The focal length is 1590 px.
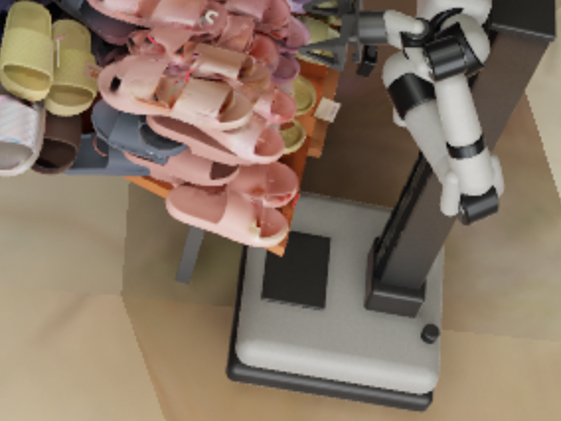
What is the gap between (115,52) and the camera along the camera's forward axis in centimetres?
312.8

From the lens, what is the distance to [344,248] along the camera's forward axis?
3.788m

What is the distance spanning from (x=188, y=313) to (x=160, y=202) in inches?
12.43

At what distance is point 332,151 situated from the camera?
164.58 inches

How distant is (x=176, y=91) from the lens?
2925 millimetres

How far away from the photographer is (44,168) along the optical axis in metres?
2.981

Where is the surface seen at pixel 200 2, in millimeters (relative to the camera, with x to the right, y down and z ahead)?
(-152, -394, 3027)

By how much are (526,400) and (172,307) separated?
0.890m

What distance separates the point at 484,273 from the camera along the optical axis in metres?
4.064

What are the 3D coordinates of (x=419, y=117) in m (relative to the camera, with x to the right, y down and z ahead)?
(0.243, -0.162, 2.761)

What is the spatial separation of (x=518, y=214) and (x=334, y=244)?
644mm

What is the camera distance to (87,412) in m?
3.653

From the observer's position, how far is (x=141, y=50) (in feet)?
9.750

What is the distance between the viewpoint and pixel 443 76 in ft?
8.316

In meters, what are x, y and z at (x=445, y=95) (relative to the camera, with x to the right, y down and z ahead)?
(0.267, -0.185, 2.560)
